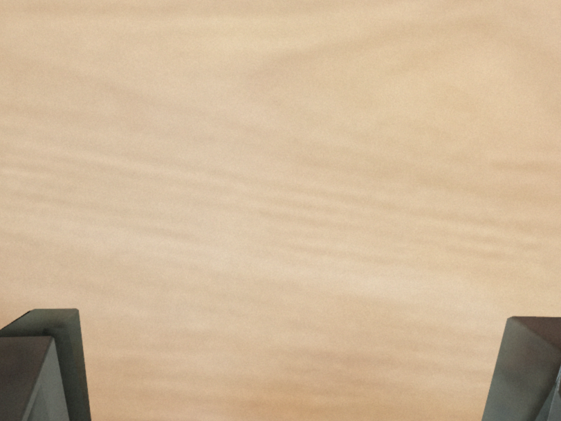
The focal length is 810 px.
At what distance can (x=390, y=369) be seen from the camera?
0.28m

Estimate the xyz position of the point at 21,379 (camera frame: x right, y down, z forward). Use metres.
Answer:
(-0.021, 0.014, 0.067)

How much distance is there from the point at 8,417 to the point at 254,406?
0.786 feet

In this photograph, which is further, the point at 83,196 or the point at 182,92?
the point at 83,196

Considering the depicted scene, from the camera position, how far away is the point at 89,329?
28.1 cm

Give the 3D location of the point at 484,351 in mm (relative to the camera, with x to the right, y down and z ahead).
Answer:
(70, 48, 275)

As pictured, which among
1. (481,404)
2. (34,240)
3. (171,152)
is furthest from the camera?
(481,404)

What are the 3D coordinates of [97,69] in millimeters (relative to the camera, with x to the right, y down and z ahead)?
(-51, -40, 231)

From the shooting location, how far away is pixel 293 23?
220mm

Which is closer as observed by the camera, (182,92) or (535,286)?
(182,92)

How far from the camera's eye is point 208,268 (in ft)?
0.87

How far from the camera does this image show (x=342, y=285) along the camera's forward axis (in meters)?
0.27

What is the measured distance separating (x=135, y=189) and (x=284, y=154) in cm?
4.8

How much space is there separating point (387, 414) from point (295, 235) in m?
0.08

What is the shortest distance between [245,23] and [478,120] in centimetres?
7.1

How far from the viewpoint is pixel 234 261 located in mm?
262

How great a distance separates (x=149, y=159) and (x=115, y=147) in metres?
0.01

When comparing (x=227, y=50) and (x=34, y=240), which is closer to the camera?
(x=227, y=50)

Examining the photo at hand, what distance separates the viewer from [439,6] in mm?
215

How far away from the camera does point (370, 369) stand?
283mm

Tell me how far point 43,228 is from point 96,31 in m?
0.07

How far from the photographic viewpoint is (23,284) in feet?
0.90

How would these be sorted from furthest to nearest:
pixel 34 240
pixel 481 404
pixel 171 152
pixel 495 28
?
pixel 481 404
pixel 34 240
pixel 171 152
pixel 495 28
